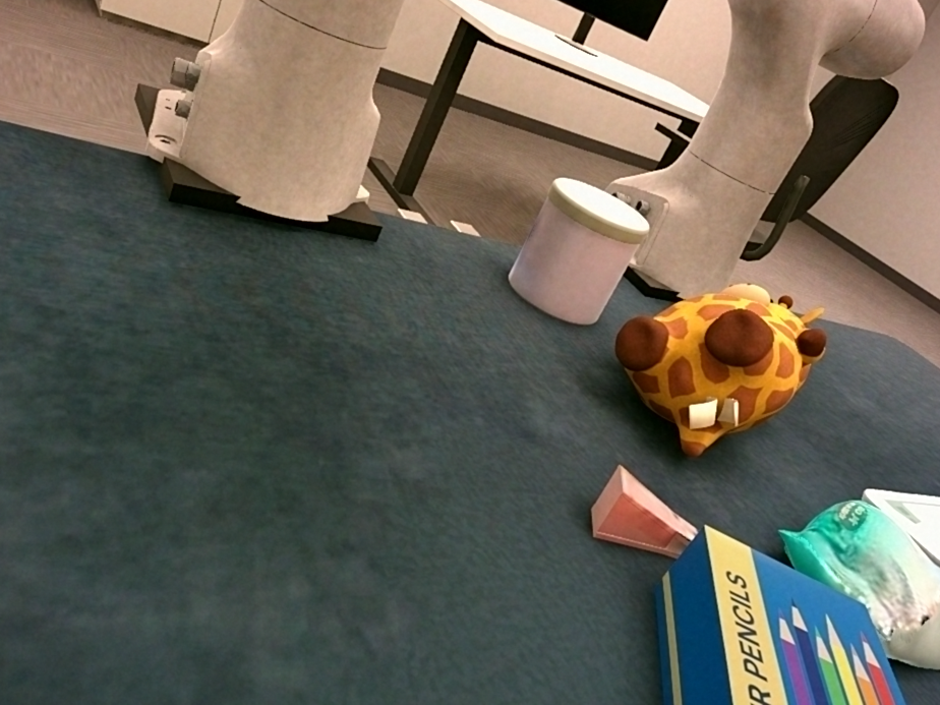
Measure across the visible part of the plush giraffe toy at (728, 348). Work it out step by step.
Real size ~ 10.2 cm
Opposite edges: (701, 296), (765, 419)
Apparent size = sqrt((765 - 701)**2 + (419 - 296)**2) = 139 px
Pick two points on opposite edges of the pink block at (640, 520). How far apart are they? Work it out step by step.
Real size ~ 3.5 cm
Opposite edges: (621, 544), (658, 499)
Apparent size = sqrt((658 - 621)**2 + (544 - 499)**2) = 58 px
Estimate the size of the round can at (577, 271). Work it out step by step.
Real size ~ 9.0 cm
Opposite edges: (523, 243), (613, 289)
Apparent size = sqrt((613 - 523)**2 + (289 - 243)**2) = 101 px
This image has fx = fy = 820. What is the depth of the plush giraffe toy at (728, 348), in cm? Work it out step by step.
Distance = focal length * real size / apparent size = 820 * 10.2 / 139 = 60.2 cm
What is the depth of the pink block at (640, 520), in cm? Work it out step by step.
Distance = focal length * real size / apparent size = 820 * 3.5 / 58 = 49.5 cm
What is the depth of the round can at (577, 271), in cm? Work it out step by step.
Distance = focal length * real size / apparent size = 820 * 9.0 / 101 = 73.1 cm
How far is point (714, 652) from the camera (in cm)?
35.7
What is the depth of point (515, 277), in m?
0.74
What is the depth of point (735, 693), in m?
0.33
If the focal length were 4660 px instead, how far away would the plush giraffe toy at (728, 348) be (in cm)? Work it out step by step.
Distance = focal length * real size / apparent size = 4660 * 10.2 / 139 = 342.0 cm
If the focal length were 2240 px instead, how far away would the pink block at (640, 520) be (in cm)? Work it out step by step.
Distance = focal length * real size / apparent size = 2240 * 3.5 / 58 = 135.2 cm
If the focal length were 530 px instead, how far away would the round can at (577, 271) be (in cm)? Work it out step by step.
Distance = focal length * real size / apparent size = 530 * 9.0 / 101 = 47.2 cm
